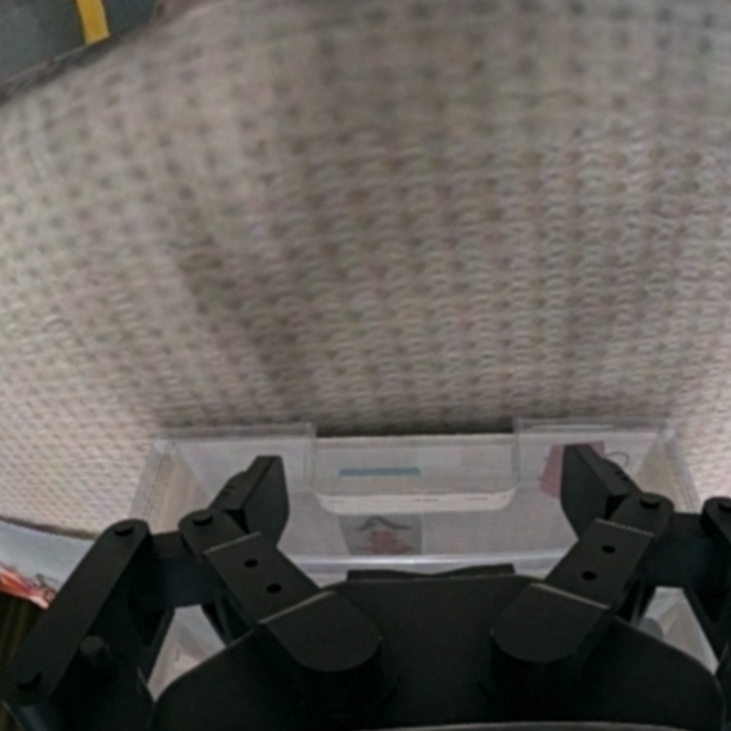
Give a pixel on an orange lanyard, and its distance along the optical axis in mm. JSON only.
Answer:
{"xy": [44, 581], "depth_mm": 349}

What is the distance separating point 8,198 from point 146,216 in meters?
0.052

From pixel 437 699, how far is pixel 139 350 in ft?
0.506

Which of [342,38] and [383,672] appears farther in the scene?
[342,38]

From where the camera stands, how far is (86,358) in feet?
0.568

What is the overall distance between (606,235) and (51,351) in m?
0.198

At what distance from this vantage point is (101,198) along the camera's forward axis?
0.417 ft

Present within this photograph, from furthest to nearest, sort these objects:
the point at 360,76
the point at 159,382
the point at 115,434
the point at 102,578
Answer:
the point at 115,434 > the point at 159,382 > the point at 360,76 > the point at 102,578

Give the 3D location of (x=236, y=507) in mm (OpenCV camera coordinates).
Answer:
(-31, 33, 113)

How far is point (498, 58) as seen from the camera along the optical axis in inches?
3.84

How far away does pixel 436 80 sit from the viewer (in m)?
0.103

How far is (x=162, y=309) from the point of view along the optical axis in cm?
15.6

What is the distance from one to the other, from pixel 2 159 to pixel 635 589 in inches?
7.67

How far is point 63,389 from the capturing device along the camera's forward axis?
0.186m

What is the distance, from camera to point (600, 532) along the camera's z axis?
0.079 metres

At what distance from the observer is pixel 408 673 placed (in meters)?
0.060

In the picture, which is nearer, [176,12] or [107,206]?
[176,12]

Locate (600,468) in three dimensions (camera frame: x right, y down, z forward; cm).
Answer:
(6.1, 2.6, 11.8)
